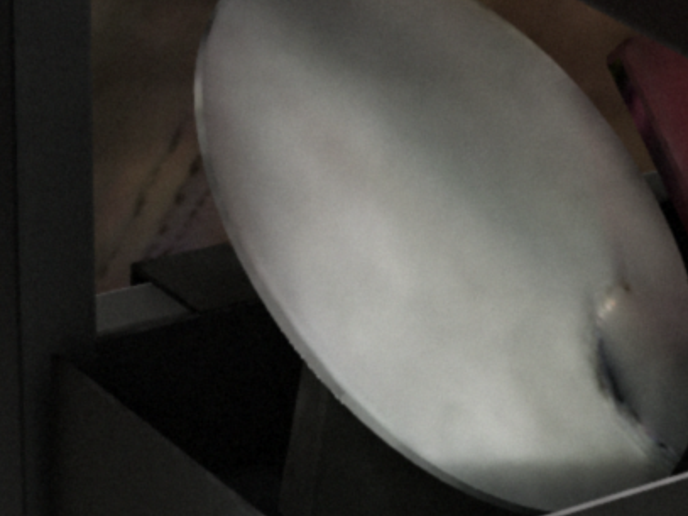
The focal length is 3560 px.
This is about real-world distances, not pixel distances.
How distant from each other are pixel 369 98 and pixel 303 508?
7.4cm

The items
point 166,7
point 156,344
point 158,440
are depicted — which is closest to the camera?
point 158,440

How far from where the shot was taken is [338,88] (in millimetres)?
631

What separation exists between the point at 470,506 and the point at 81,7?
11.0 centimetres

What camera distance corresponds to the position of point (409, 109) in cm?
64.1

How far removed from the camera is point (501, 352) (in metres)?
0.618

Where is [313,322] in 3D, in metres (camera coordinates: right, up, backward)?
(-0.005, -0.011, -0.590)

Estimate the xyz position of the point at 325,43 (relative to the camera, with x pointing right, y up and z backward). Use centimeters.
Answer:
(-0.3, 3.8, -63.5)

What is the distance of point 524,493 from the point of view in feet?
1.968

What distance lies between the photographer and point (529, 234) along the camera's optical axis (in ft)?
2.112

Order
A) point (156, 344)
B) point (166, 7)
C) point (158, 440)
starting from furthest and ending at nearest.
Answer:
point (166, 7)
point (156, 344)
point (158, 440)

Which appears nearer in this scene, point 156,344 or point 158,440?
point 158,440

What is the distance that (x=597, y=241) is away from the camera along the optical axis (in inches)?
25.85

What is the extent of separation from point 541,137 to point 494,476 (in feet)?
0.292

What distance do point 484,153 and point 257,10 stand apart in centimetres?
5.2

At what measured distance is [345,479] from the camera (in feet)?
2.051

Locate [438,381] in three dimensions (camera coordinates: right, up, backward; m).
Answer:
(0.016, -0.021, -0.602)

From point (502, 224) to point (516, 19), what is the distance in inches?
4.39

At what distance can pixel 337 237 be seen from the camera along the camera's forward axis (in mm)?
607

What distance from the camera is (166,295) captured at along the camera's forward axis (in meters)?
0.658

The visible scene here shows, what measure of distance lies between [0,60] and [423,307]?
0.276 ft

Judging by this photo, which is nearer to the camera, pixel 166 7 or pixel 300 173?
pixel 300 173

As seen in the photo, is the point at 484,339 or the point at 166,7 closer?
the point at 484,339
